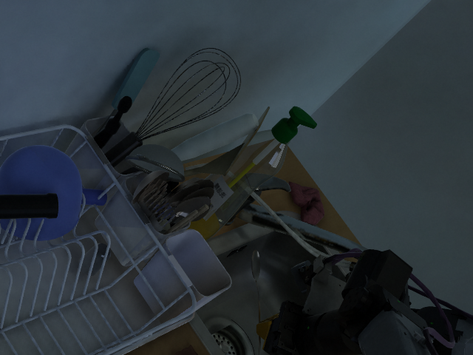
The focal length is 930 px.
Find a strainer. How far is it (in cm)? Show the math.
Pixel: (158, 159)
Edges: (131, 152), (183, 169)
Span in pixels = √((183 - 131)² + (169 - 152)²) = 55 px
Real span ≈ 7.1 cm
Depth = focal length · real span / span in pixels = 930 · 7.1 / 55 = 120.1 cm
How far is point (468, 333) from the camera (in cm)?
126.8
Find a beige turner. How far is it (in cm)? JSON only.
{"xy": [225, 163], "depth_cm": 125.4}
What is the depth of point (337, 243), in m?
1.49
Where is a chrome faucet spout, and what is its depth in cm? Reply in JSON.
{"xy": [261, 217], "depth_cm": 151.5}
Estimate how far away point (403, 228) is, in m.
2.11
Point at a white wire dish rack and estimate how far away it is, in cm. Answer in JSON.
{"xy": [120, 188], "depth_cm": 125.1}
